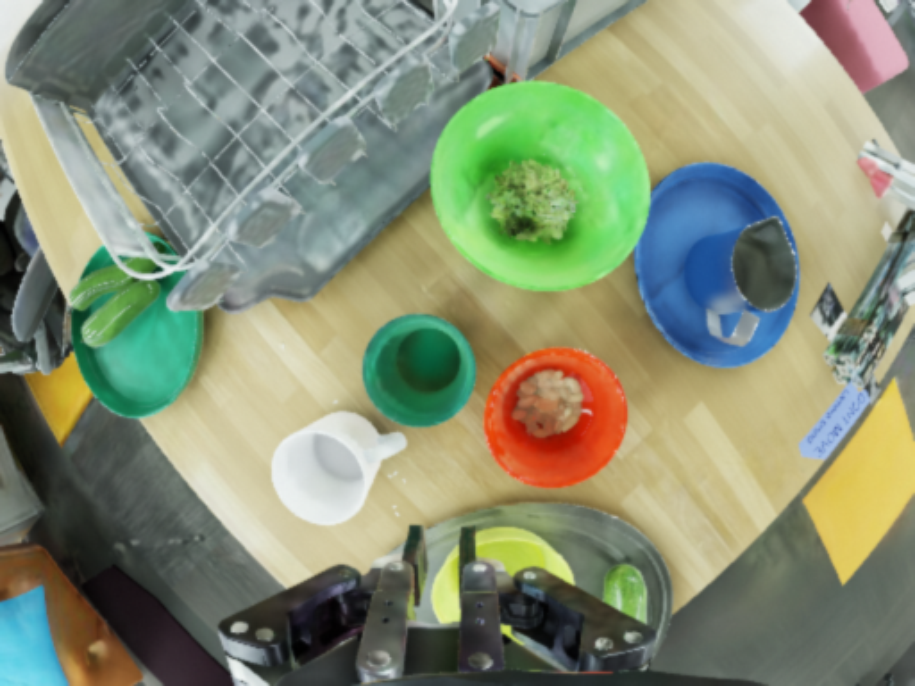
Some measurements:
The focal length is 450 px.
> Tell me whether the silver metal pitcher is above or below the gripper axis in the wrist view, and how far.
Options: down 5.9 in | up 5.9 in
up 5.9 in
> Is the dark green cup at <422, 383> located at the right of the gripper, in this picture?
Options: No | Yes
No
> Tell me how to nudge the arm so it's aiming right at the spot at <365, 159>.
Options: left 2.7 in; down 9.5 in | right 2.7 in; down 9.5 in | left 2.7 in; up 9.5 in | right 2.7 in; up 9.5 in
left 2.7 in; up 9.5 in
> Describe the move, relative to the hand, that would put the fingertips at the green cucumber at <133, 293>.
Options: right 11.6 in; up 5.4 in; forward 5.9 in | right 11.6 in; down 5.4 in; forward 5.9 in | left 11.6 in; down 5.4 in; forward 5.9 in | left 11.6 in; up 5.4 in; forward 5.9 in
left 11.6 in; up 5.4 in; forward 5.9 in
